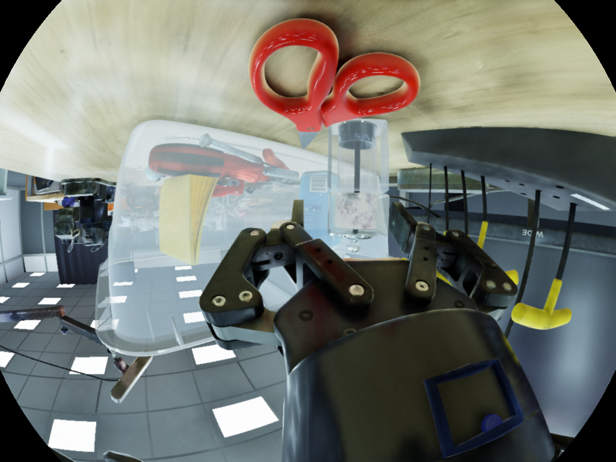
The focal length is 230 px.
Question: Lateral shift needed to align the end effector with pixel column 266, row 129, in cm? Return JSON. Count right as positive.
Answer: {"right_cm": -6.2}

Question: How far ahead, along the approach direction, is pixel column 73, row 215 from the gripper fingers, in cm? Return JSON.
Answer: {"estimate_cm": 7.6}

Question: what's the in-plane offset to pixel column 75, row 171 from the tool tip's line
(in cm) Return JSON. Use signs: + is right and up.
Answer: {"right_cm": -39.5, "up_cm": 4.0}

Question: How far across, left or right, is pixel column 73, row 215 from the jaws, in cm? Return JSON. Positive means right.
Answer: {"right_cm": -43.6}

Question: How far ahead of the fingertips is pixel column 266, row 129, measured along the gripper's pointing direction, in cm? Return JSON.
Answer: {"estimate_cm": 2.8}

Question: how about pixel column 266, row 129, up or down from the gripper's centerline in the gripper cam? Return JSON.
Answer: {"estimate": "up"}

